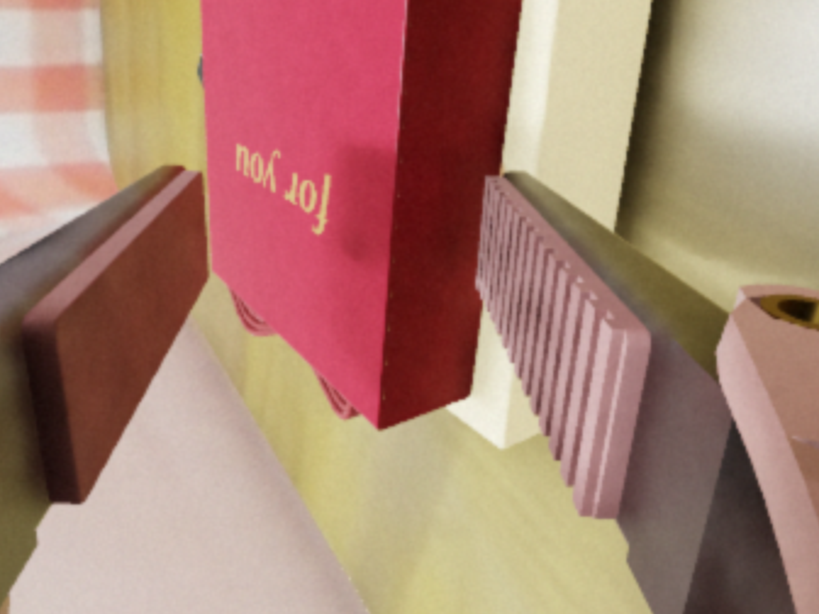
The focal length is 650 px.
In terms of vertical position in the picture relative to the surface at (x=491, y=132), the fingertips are further down.
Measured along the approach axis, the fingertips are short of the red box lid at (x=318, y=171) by 1.9 centimetres.
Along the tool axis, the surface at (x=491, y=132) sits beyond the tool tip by 0.9 centimetres.
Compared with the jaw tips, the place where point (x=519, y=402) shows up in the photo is lower.
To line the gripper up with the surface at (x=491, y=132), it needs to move 2.6 centimetres right.
